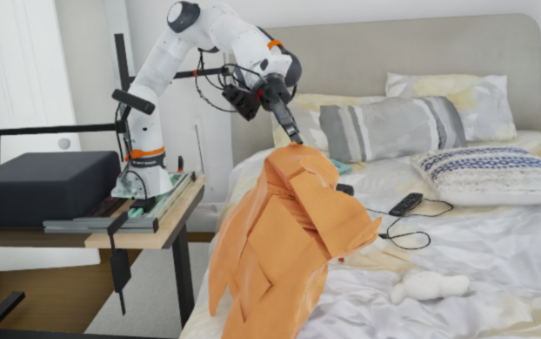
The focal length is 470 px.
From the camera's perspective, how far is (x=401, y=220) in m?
1.620

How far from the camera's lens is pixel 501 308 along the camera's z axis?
1116 mm

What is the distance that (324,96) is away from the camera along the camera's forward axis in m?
2.562

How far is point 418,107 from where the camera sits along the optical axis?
2.282 meters

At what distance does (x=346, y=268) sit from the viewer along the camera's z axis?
131.6 centimetres

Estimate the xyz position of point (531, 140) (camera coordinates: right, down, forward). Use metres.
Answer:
(1.257, -0.139, 2.305)

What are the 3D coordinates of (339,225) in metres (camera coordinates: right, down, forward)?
(0.127, 0.103, 0.876)

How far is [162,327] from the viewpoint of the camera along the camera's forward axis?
218.5 cm

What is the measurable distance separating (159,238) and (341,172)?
916 mm

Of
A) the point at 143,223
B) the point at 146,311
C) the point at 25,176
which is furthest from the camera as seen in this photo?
the point at 146,311

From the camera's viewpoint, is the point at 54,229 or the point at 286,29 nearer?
the point at 54,229

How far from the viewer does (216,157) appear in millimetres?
3004

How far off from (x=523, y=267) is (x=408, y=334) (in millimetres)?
511

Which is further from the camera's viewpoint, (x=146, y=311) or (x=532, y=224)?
(x=146, y=311)

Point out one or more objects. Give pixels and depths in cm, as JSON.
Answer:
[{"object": "floral pillow", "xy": [484, 118], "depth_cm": 235.8}, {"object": "black cord", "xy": [384, 236], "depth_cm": 148.9}, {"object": "white plush toy", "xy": [429, 284], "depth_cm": 115.6}, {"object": "gray striped pillow", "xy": [384, 138], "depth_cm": 221.0}, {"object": "blue patterned pillow", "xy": [472, 172], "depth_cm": 170.5}, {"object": "black remote control", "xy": [413, 199], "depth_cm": 175.6}]

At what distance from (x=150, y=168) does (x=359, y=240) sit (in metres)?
1.024

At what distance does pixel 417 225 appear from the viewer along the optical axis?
5.194 ft

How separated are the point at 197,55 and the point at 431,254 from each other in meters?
1.914
